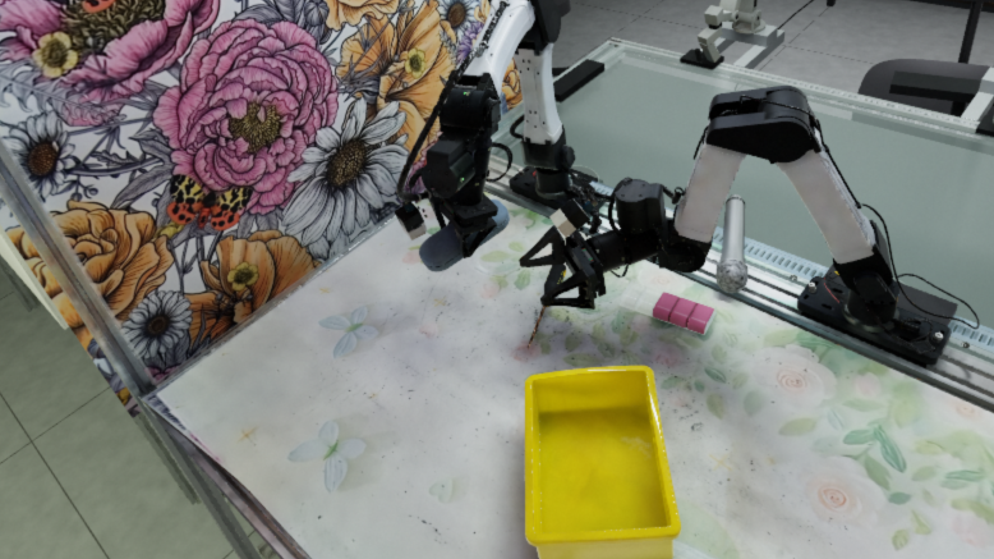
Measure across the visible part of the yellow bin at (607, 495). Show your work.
Real span ≈ 17.6 cm
Opposite edges: (525, 468), (667, 461)
Span in the image = √((667 − 525)² + (468 − 461)²) = 142 px
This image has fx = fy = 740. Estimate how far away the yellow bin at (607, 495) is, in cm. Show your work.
Distance = focal length × real span ÷ span in the image = 740 × 17.6 ÷ 142 = 91.7 cm
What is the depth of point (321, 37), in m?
1.348
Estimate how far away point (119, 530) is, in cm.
190.9
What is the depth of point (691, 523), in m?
0.919
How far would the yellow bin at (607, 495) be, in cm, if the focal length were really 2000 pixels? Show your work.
Distance = focal length × real span ÷ span in the image = 2000 × 17.6 ÷ 142 = 247.9 cm
